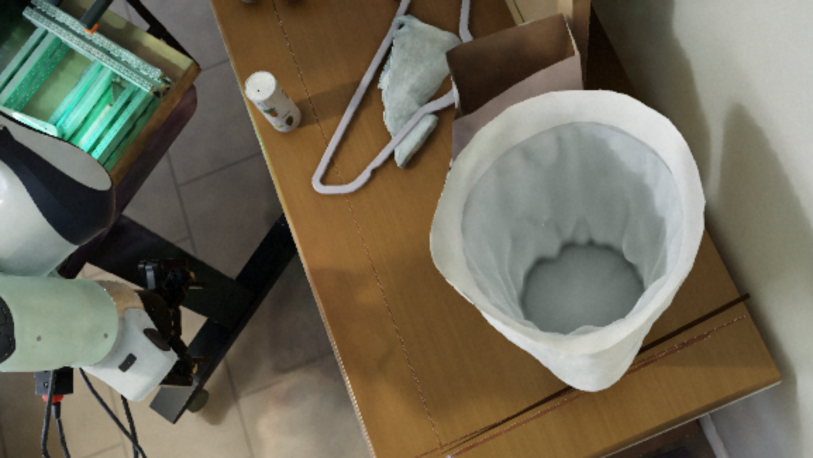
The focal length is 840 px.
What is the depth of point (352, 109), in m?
1.146
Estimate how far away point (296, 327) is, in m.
2.018
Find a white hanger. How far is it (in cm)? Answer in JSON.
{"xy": [396, 141], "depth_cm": 112.6}
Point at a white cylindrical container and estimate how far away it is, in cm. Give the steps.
Location: (267, 85)
Opposite edges: (250, 75), (295, 127)
Apparent size = √((295 − 250)² + (127 − 75)²) = 69 px
True size ≈ 9.5 cm
Distance from the camera = focal length × true size ÷ apparent size = 840 × 9.5 ÷ 69 = 115.7 cm
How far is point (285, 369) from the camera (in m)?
1.997
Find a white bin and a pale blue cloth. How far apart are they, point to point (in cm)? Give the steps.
White bin: at (603, 196), depth ≈ 92.5 cm
Pale blue cloth: at (419, 82), depth ≈ 112.7 cm
Difference in the image plane ≈ 28.5 cm
Depth difference = 112.7 − 92.5 = 20.2 cm
Total distance = √(difference in the image plane² + depth difference²) = √(28.5² + 20.2²) = 34.9 cm
